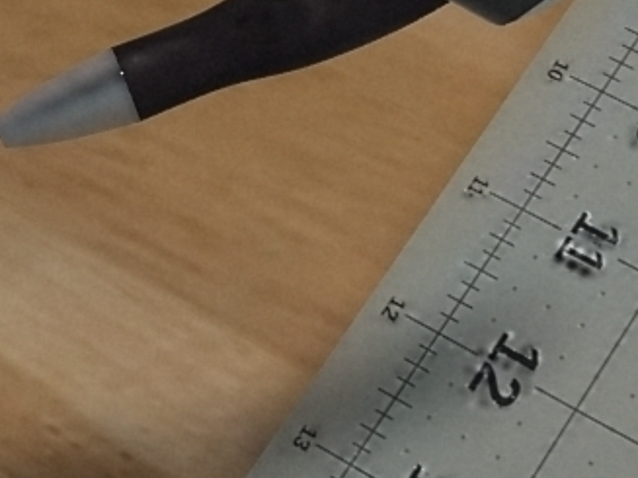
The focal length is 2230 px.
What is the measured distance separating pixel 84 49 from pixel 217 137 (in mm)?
31

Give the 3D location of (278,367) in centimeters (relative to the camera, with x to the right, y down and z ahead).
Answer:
(-0.7, 2.0, 35.6)

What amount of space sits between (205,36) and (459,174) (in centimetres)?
9.5

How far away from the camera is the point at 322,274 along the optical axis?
362 mm

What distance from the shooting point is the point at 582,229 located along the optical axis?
0.357 meters

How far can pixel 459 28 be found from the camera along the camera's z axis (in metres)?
0.380

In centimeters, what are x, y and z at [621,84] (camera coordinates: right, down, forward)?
(5.0, -2.6, 36.8)

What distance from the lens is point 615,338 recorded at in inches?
13.69

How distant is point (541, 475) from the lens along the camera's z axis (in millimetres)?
339

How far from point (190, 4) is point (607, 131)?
0.078 m

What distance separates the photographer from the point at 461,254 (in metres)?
0.358

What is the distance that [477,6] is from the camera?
10.01 inches

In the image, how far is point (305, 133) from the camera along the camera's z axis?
375 mm

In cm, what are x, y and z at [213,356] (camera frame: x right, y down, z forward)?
(-1.7, 1.9, 35.8)

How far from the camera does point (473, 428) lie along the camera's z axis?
0.344m
